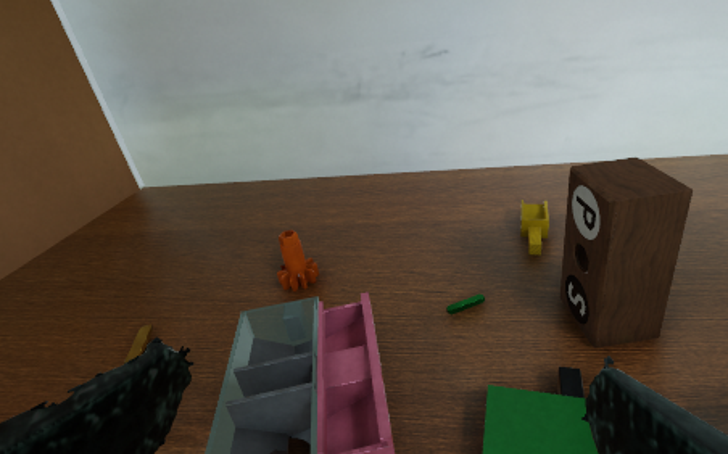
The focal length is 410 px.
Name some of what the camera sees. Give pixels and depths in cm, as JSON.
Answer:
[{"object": "orange gear shaft", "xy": [301, 269], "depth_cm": 41.7}, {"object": "cover", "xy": [619, 202], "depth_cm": 23.5}, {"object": "yellow scoop", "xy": [530, 227], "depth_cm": 42.0}, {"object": "pink open-top container", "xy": [314, 390], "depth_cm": 24.6}]

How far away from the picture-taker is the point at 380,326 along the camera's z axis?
359 millimetres

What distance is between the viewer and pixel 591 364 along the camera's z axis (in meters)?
0.289

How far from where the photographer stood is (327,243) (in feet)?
1.594

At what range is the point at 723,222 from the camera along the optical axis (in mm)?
394

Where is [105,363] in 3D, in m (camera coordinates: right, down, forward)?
(-0.216, 0.113, 0.381)

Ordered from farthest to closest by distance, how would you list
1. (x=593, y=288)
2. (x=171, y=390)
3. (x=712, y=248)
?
(x=712, y=248) > (x=593, y=288) > (x=171, y=390)

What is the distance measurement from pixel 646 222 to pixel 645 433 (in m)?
0.220

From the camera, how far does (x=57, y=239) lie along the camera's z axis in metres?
0.603

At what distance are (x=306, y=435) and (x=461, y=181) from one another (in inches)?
15.72

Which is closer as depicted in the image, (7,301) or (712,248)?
(712,248)

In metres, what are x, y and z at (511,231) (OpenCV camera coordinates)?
(0.167, 0.004, 0.446)

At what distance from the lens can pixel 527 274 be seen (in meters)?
0.381

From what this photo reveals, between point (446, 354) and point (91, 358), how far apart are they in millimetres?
307

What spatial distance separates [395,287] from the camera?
15.70 inches

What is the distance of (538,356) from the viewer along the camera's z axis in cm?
30.3

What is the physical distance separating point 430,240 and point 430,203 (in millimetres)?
87

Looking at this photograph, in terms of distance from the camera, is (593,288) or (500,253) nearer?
(593,288)
